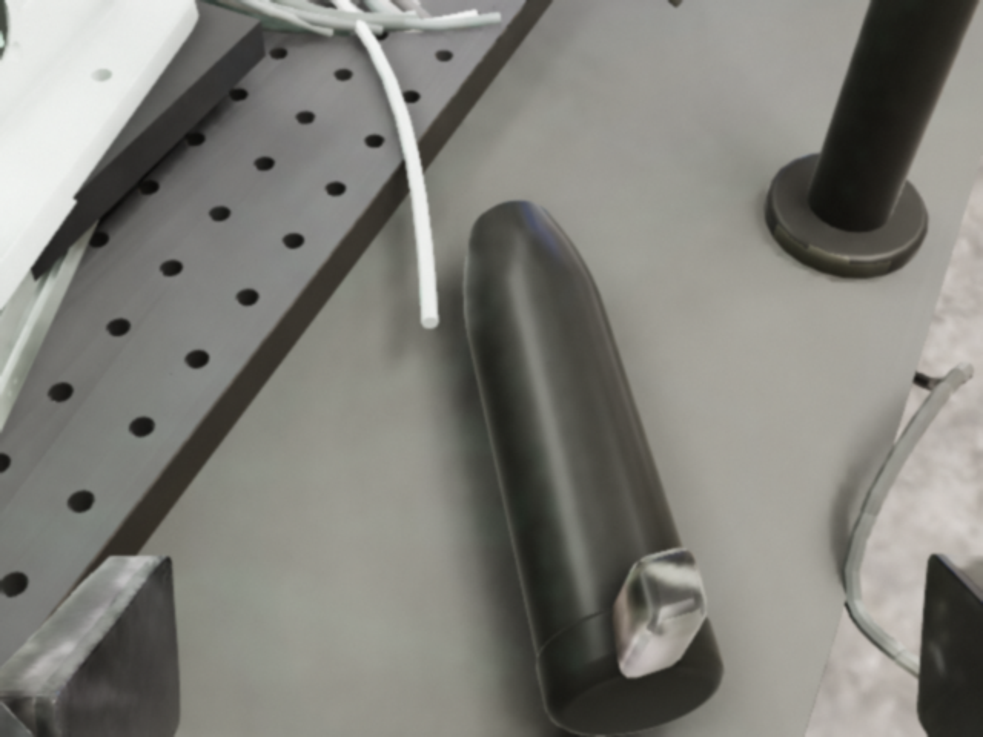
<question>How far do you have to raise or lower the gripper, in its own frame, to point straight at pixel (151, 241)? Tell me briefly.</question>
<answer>Shift 25 millimetres up to line up.</answer>
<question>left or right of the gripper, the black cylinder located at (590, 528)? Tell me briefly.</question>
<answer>Right!</answer>
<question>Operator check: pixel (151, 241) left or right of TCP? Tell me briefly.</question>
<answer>Pixel (151, 241)? left.</answer>
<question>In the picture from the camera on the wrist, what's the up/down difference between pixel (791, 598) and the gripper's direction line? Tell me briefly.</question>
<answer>Roughly 59 millimetres down.</answer>
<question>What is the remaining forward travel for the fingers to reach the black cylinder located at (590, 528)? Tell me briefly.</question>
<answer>Estimated 109 millimetres.</answer>
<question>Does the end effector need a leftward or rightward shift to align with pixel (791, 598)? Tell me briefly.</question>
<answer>Confirmed: right.</answer>
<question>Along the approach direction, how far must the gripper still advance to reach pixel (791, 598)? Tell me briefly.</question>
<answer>Around 139 millimetres to go.</answer>
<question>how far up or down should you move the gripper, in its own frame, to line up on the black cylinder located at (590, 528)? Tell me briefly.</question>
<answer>You'd move 30 millimetres down.</answer>
